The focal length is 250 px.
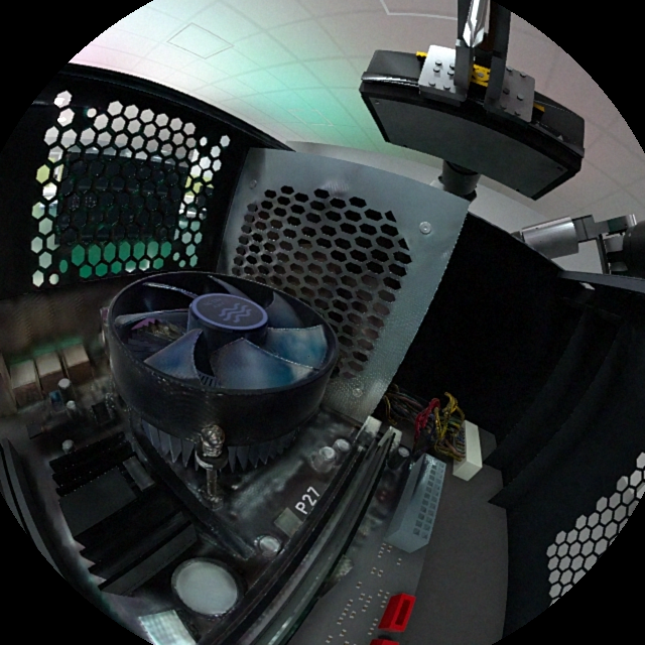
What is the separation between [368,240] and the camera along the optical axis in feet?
0.416

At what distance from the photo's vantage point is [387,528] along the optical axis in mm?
80

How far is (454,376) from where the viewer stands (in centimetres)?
20.0

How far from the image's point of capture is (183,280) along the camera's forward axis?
0.119 metres

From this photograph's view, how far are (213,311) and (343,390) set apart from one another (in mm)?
94

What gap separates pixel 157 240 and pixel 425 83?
17.3 cm

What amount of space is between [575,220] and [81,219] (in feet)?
3.159

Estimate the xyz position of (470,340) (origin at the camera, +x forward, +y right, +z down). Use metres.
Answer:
(0.188, 0.126, 0.015)

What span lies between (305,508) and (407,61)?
0.246 meters

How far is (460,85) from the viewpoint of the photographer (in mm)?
72

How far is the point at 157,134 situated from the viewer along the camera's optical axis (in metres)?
0.082

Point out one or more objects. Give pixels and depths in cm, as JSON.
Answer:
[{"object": "blue cpu cooler fan", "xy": [282, 363], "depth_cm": 7.9}, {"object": "memory stick", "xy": [300, 601], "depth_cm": 3.5}]

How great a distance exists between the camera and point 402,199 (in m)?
0.110

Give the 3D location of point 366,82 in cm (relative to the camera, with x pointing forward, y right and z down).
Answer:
(10.3, 2.7, -14.9)

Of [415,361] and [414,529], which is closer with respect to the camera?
[414,529]

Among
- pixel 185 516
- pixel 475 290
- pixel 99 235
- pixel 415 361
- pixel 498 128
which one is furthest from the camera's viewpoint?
pixel 99 235

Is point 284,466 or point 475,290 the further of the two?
point 475,290

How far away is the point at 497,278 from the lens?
0.550ft
